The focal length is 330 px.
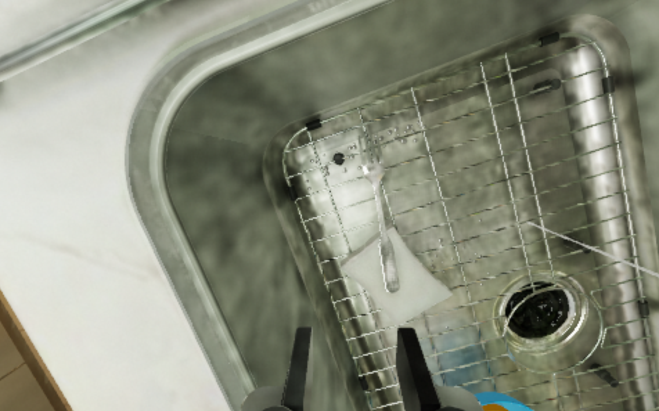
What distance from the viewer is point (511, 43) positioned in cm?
34.2

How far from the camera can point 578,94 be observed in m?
0.365

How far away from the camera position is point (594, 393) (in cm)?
43.0

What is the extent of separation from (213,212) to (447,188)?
0.920ft

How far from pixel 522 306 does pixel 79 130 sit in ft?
1.674

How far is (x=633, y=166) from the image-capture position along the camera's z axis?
1.148ft

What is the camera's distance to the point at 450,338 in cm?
42.9

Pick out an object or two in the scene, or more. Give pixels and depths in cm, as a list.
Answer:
- fork (377, 168): 34.9 cm
- white sponge (406, 303): 37.0 cm
- sink rack (543, 85): 35.2 cm

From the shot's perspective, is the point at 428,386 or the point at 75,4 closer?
the point at 428,386

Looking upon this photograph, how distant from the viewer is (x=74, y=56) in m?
0.150

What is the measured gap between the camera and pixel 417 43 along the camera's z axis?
0.244m

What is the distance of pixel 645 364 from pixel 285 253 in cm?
48.8

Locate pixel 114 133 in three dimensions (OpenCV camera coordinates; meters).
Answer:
(-0.099, -0.033, 0.155)

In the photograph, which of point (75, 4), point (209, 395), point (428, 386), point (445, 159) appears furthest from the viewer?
point (445, 159)

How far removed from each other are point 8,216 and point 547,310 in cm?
55.3

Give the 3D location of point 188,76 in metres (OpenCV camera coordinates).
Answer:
(-0.070, -0.064, 0.169)

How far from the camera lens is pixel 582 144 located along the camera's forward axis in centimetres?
37.5

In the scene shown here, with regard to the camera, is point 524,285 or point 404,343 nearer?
point 404,343
